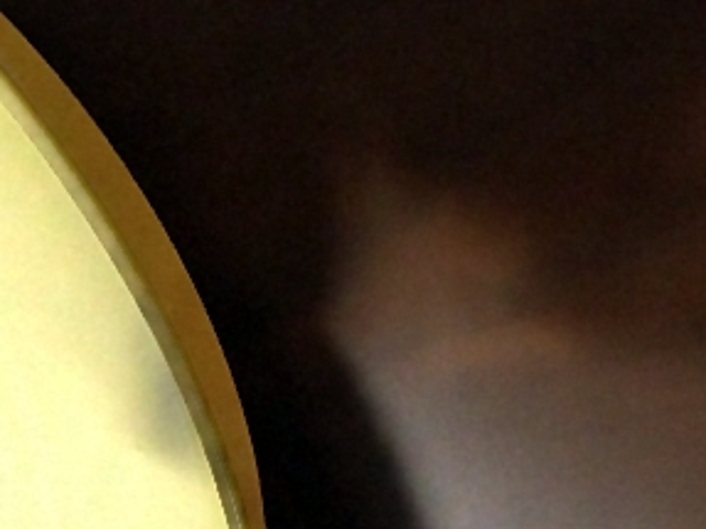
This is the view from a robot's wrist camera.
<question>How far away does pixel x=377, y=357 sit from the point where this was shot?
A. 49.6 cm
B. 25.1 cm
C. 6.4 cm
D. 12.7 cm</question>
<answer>D</answer>
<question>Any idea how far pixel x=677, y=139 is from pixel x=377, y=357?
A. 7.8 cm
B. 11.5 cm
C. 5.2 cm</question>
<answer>C</answer>
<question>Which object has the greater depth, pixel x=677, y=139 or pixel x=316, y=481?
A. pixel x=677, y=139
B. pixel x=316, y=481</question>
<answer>B</answer>
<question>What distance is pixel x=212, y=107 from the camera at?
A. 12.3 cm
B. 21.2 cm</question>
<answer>A</answer>
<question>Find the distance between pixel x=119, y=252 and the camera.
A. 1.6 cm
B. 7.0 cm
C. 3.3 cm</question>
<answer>B</answer>
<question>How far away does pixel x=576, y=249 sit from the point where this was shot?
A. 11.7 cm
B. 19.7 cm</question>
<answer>A</answer>
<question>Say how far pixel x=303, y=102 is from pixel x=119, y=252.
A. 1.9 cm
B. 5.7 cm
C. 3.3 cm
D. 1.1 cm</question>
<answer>B</answer>
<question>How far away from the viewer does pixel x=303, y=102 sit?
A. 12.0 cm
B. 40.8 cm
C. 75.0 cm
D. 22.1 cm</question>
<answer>A</answer>
